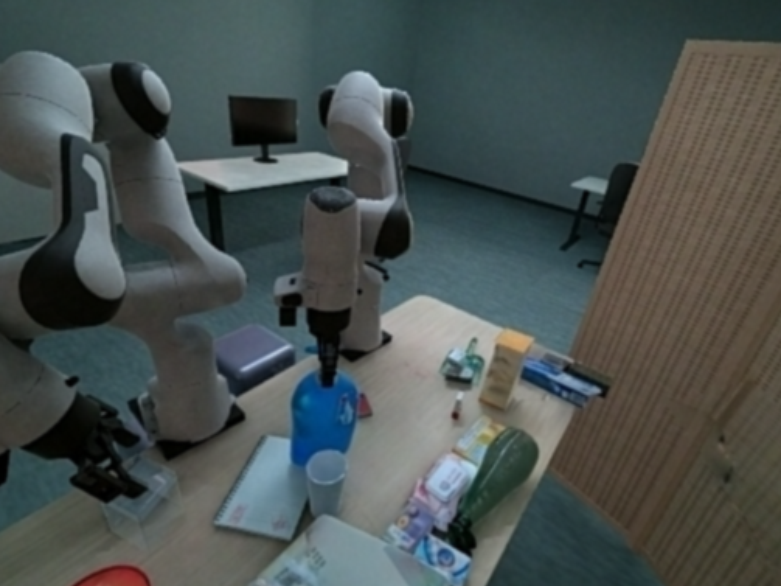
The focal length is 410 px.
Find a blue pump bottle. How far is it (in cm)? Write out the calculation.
Position in the image: (326, 425)
Edge pixels: (292, 418), (356, 420)
Span in the image = √((356 − 292)² + (420 − 418)²) = 64 px
Real span ≈ 12.7 cm
Distance from the camera = focal length × real span / span in the image = 410 × 12.7 / 64 = 81.4 cm
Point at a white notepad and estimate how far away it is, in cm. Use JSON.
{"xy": [278, 504], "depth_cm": 78.8}
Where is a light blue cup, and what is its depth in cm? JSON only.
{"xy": [317, 468], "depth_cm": 78.8}
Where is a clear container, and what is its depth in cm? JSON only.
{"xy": [148, 532], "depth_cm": 67.7}
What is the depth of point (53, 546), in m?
0.683
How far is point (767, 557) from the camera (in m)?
1.165
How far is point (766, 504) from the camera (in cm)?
117.0
